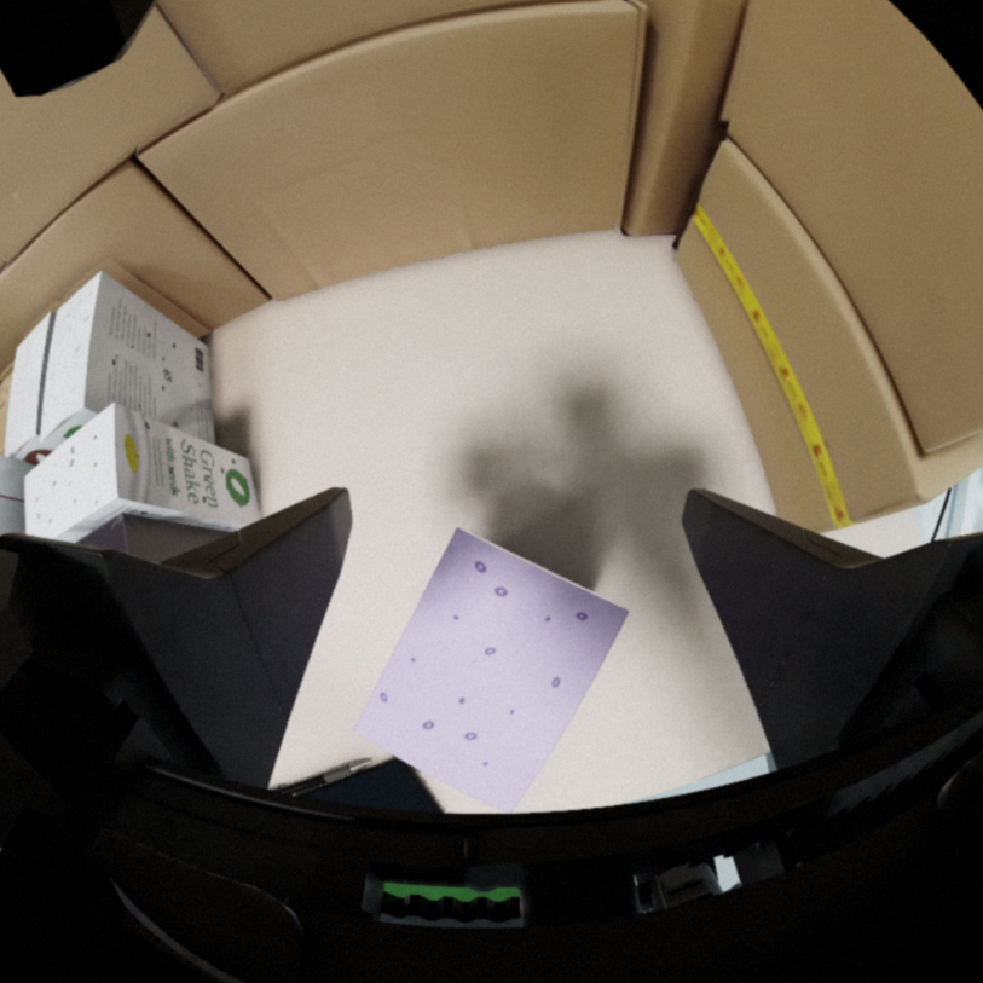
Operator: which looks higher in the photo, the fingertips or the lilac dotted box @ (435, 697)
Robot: The fingertips.
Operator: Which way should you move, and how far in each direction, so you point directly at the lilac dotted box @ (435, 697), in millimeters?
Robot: Left by 30 mm, down by 112 mm.
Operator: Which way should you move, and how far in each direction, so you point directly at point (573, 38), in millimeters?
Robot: Right by 46 mm, up by 222 mm.
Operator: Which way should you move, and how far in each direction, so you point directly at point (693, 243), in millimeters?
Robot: Right by 167 mm, up by 99 mm.
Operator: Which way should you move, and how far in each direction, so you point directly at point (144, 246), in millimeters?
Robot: Left by 298 mm, up by 115 mm.
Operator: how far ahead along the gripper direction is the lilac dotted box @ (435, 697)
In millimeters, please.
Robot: 30 mm.
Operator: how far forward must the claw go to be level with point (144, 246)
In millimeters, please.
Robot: 235 mm.
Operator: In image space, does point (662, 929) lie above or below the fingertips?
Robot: Below.
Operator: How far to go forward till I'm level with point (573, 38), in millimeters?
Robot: 177 mm.
